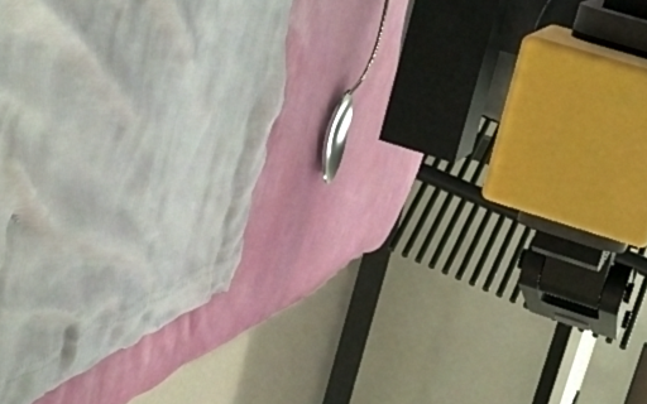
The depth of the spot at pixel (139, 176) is 52.4 centimeters.
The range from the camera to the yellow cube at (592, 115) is 25.2 centimeters.
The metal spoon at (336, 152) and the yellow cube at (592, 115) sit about 52.4 centimeters from each other.
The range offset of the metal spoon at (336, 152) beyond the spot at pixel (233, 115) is 17.2 centimeters.
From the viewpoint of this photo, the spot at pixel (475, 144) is 167.5 centimeters away.
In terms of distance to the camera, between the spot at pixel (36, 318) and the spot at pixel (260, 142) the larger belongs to the spot at pixel (260, 142).
